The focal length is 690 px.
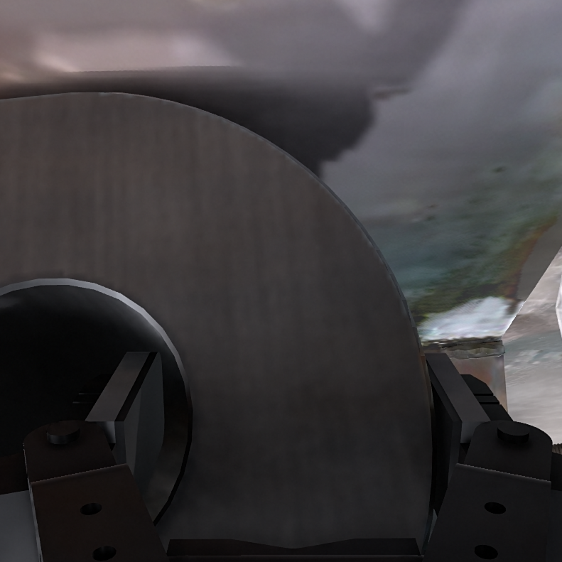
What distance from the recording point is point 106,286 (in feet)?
0.444

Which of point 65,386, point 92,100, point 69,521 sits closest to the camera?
point 69,521

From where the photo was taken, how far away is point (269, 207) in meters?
0.140

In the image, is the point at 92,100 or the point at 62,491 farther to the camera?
the point at 92,100

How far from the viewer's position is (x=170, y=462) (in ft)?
1.130

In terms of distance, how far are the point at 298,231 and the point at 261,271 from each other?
0.011 meters

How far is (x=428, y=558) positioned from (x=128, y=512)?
0.112ft

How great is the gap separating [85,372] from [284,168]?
0.089 metres

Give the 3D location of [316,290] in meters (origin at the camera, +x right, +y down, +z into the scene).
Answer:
(0.007, 0.002, 0.133)

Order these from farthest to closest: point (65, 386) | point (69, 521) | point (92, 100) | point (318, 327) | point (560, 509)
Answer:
point (65, 386), point (92, 100), point (318, 327), point (560, 509), point (69, 521)

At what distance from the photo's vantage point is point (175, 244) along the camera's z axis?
13.8 centimetres

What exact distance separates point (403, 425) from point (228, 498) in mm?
34

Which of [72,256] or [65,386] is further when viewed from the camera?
[65,386]

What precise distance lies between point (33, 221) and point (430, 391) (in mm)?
86

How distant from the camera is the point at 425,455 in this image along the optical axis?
120 mm

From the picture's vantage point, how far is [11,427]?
17.7cm

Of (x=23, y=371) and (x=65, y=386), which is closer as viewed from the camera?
(x=23, y=371)

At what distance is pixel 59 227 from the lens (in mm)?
141

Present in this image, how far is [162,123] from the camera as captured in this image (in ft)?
0.486

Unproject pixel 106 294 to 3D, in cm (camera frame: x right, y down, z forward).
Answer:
(-3.4, 0.3, 13.6)

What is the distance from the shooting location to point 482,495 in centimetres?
8.3

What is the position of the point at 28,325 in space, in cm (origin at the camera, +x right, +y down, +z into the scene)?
(-5.6, 1.0, 15.4)

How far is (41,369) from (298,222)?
0.267 feet
